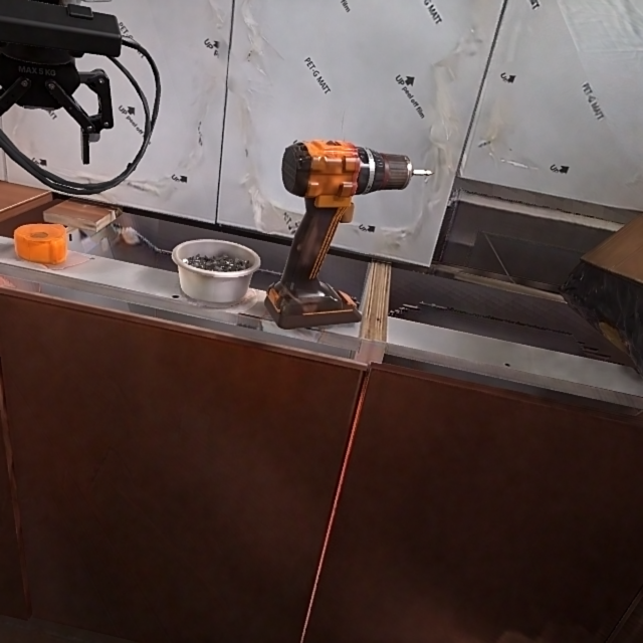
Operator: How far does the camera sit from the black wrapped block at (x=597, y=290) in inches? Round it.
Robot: 32 inches
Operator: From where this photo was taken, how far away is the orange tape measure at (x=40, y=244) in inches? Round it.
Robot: 29 inches
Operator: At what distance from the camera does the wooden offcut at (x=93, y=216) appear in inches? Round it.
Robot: 37 inches
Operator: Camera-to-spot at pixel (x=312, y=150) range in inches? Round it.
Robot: 24 inches
